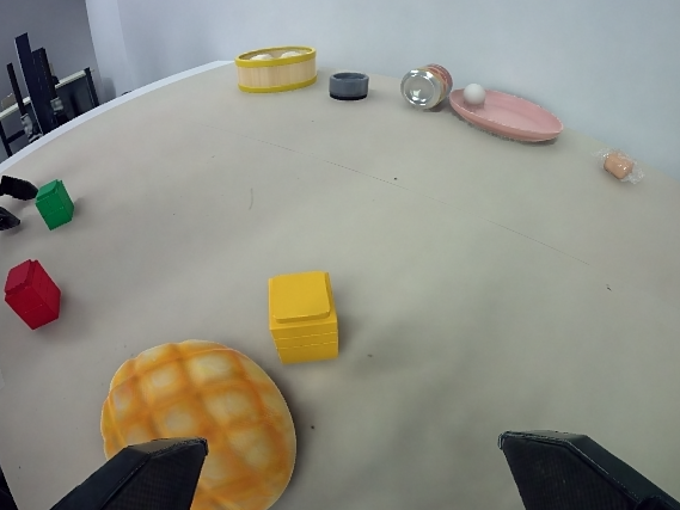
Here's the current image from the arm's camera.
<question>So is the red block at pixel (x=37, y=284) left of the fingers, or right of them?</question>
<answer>left</answer>
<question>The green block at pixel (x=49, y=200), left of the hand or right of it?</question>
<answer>left</answer>
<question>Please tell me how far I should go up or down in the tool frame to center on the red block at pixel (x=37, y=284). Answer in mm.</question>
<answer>up by 27 mm</answer>
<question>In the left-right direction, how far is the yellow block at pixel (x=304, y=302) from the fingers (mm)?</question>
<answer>left by 22 mm</answer>
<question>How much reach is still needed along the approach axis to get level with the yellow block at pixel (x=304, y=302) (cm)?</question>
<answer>about 7.2 cm</answer>
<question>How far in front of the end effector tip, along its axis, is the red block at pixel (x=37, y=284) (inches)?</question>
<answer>about 3.3 in</answer>
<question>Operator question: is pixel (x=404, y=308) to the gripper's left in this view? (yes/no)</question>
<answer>no</answer>
